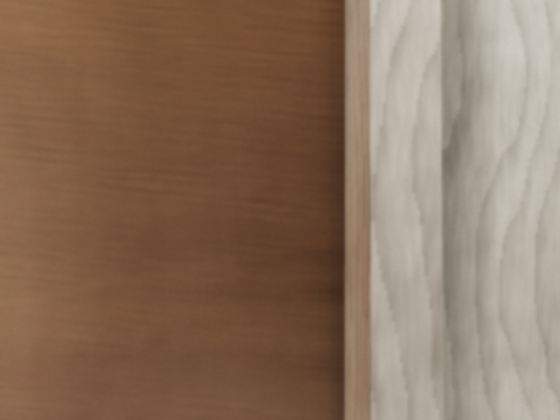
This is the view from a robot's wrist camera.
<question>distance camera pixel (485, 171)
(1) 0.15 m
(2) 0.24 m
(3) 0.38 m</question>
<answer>1</answer>
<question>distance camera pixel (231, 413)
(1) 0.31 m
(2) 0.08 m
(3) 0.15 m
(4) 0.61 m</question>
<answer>3</answer>
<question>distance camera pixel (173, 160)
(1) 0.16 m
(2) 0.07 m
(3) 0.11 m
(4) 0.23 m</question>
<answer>1</answer>
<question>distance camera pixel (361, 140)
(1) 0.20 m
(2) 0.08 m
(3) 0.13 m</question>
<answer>3</answer>
